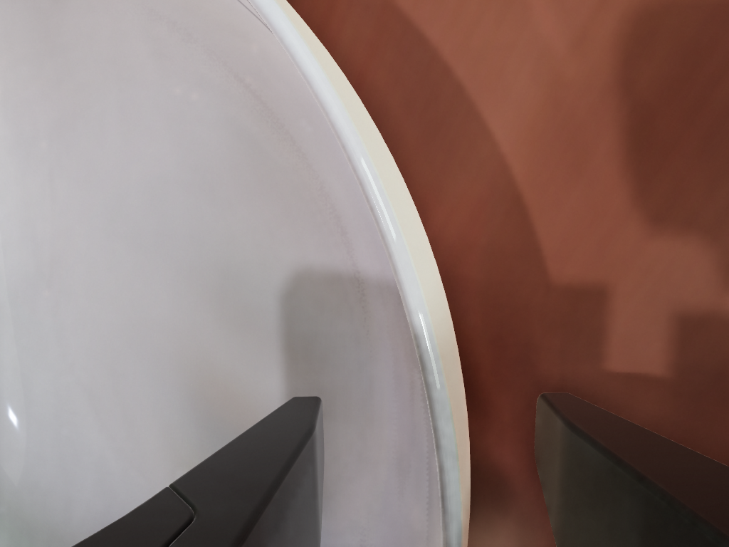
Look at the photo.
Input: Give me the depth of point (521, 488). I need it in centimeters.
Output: 12.9 cm.
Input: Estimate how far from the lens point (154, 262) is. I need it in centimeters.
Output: 16.5 cm.
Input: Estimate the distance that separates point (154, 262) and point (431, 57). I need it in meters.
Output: 0.080 m.
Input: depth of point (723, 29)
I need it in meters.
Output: 0.094 m.
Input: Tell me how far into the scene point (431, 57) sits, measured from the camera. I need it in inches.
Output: 4.7 in.
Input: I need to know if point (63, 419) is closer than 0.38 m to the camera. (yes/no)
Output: Yes.
